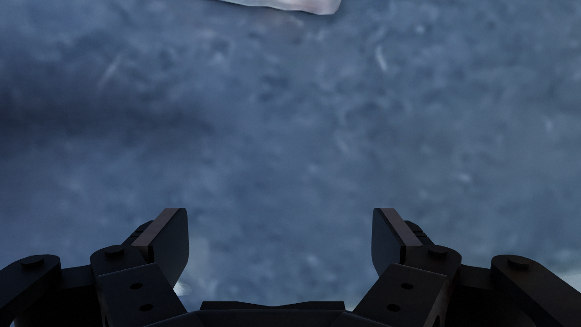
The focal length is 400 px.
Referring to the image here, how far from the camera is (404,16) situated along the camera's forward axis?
25.9 centimetres

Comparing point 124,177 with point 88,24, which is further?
point 124,177

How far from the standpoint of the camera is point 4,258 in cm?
29.3

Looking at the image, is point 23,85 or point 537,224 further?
point 537,224

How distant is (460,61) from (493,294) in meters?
0.20

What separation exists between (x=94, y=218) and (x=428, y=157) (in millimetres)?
238

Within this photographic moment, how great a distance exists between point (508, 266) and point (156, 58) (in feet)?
0.77

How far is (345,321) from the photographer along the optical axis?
0.07 m

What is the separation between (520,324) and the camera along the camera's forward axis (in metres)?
0.10

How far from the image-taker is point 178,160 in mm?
278

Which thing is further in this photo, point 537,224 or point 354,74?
point 537,224

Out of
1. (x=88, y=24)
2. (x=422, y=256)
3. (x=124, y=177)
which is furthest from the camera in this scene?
(x=124, y=177)

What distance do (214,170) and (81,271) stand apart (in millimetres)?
174

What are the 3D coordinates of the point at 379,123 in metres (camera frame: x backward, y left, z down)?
(-0.271, -0.059, -0.026)

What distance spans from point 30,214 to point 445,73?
0.30 meters

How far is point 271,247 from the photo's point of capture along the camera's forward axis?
0.29m

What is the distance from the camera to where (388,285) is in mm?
82

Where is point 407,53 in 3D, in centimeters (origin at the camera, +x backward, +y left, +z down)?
(-26.4, -7.6, -7.1)

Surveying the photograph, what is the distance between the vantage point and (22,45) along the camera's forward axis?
259 mm

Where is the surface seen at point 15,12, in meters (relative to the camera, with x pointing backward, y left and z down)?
(-0.254, 0.173, -0.095)

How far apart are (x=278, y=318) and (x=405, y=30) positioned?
228 millimetres

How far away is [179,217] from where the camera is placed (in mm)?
142

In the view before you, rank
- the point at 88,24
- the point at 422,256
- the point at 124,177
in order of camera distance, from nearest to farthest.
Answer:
1. the point at 422,256
2. the point at 88,24
3. the point at 124,177
